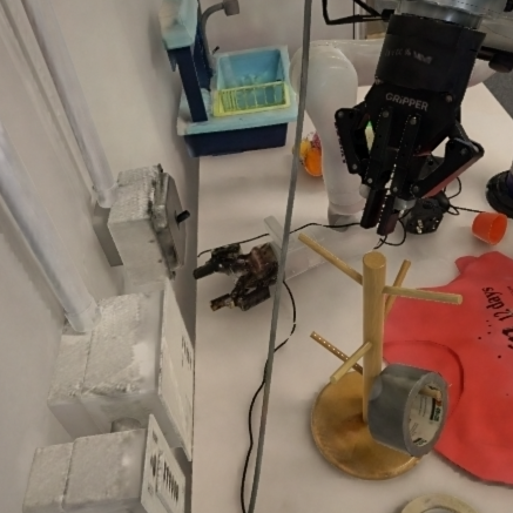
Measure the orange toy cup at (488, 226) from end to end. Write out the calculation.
Real size: about 5.4 cm
Edge pixels: (482, 240), (495, 213)
Size in pixels = sqrt((495 - 482)^2 + (240 - 213)^2) = 30 px
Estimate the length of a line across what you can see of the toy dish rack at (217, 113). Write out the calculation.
Real size: about 18.3 cm
Edge pixels: (213, 104), (288, 94)
Size in pixels = sqrt((288 - 213)^2 + (104 - 94)^2) = 76 px
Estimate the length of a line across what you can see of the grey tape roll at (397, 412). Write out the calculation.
Real size: about 10.1 cm
Edge pixels: (396, 450), (417, 367)
Size in pixels = sqrt((417 - 396)^2 + (450 - 367)^2) = 86 px
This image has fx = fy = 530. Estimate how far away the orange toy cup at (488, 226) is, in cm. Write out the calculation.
Distance = focal length * real size / size in pixels = 530 * 5.4 / 30 = 95.4 cm
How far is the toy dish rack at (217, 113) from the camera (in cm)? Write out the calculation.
Distance = focal length * real size / size in pixels = 530 * 18.3 / 76 = 127.6 cm
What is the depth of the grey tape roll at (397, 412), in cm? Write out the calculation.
Distance = focal length * real size / size in pixels = 530 * 10.1 / 86 = 62.2 cm
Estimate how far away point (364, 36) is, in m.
1.622
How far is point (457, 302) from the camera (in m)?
0.477
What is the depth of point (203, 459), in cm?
76.5
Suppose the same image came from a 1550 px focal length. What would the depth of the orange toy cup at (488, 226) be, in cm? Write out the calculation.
Distance = focal length * real size / size in pixels = 1550 * 5.4 / 30 = 279.0 cm
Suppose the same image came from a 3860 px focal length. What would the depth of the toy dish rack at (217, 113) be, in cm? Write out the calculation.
Distance = focal length * real size / size in pixels = 3860 * 18.3 / 76 = 929.4 cm
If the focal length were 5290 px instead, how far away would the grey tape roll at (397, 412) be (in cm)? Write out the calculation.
Distance = focal length * real size / size in pixels = 5290 * 10.1 / 86 = 621.3 cm
